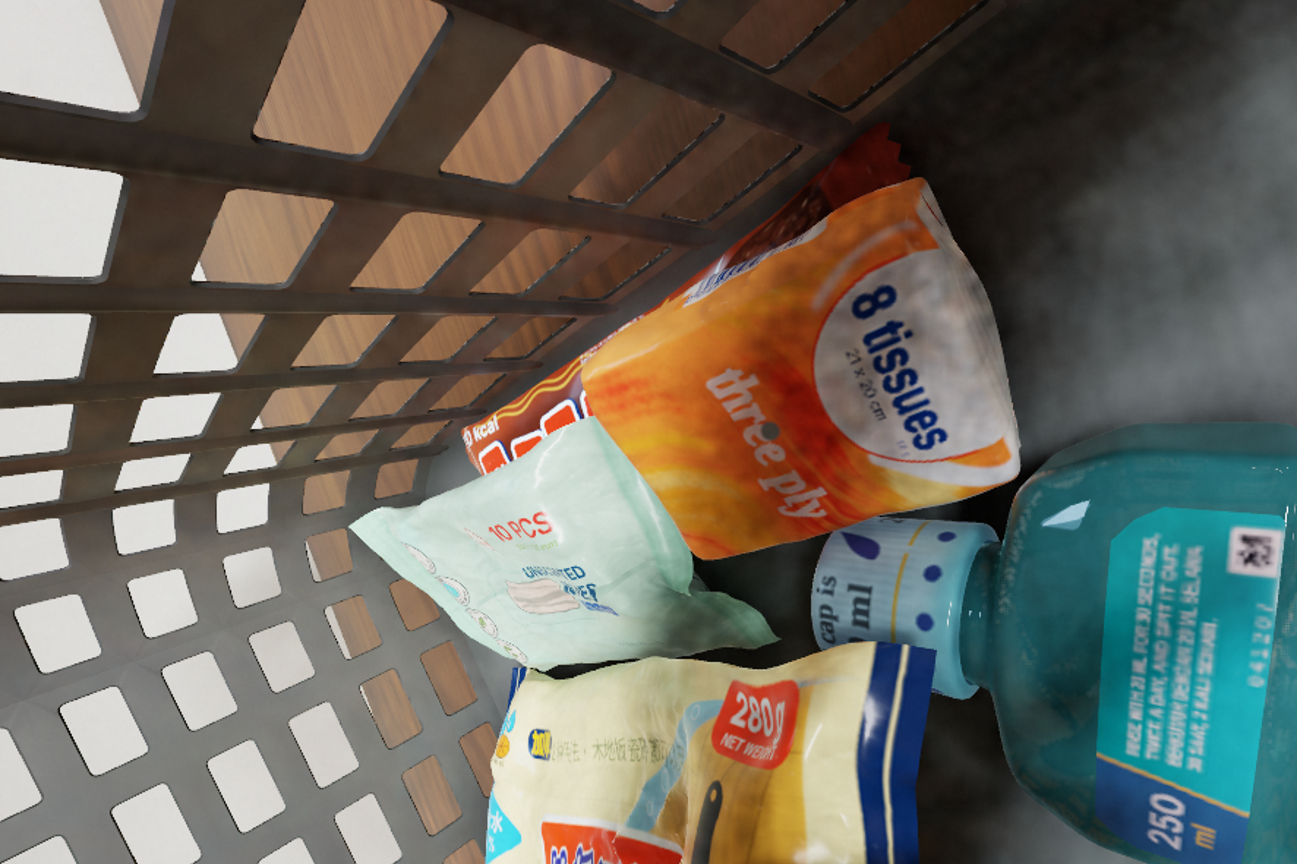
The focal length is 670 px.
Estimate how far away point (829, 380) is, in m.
0.12
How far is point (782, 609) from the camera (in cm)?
18.6
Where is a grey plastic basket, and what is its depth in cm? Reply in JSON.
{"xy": [1124, 107], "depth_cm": 11.0}
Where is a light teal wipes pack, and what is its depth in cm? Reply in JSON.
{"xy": [597, 570], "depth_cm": 16.7}
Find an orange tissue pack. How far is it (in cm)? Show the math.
Pixel: (729, 421)
Endpoints: (651, 489), (992, 308)
Size in the image = √((992 − 651)² + (489 − 308)²) = 386 px
Real size ≈ 7.4 cm
Distance from the camera = focal length × real size ÷ size in the image = 670 × 7.4 ÷ 386 = 12.8 cm
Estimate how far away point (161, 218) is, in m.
0.09
